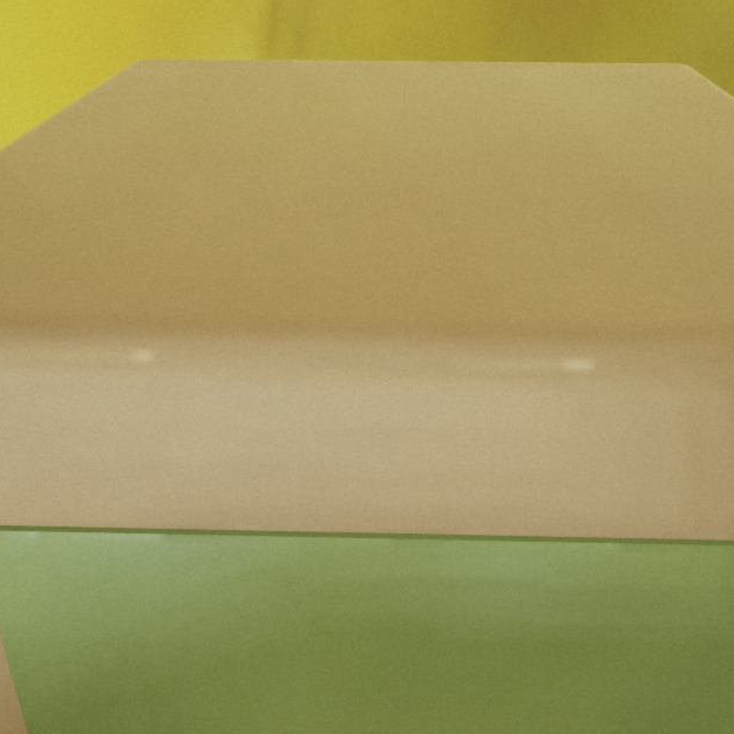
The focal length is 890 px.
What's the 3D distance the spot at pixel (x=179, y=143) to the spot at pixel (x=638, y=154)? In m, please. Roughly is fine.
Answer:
About 0.03 m.
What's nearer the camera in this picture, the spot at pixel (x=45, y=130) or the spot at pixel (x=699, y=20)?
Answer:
The spot at pixel (x=45, y=130) is closer to the camera.
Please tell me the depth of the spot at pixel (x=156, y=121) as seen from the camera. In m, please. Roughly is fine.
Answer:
The spot at pixel (x=156, y=121) sits about 0.07 m away.
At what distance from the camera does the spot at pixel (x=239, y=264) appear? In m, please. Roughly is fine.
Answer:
Maybe 0.04 m.
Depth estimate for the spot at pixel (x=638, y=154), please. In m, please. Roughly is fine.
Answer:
I'd estimate 0.06 m.
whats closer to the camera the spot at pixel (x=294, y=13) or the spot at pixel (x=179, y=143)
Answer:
The spot at pixel (x=179, y=143) is closer.
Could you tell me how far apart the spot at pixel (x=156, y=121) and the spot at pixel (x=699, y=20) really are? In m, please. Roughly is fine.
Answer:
Just about 0.24 m.
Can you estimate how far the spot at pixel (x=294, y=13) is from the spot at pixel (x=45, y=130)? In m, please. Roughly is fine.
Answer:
~0.23 m
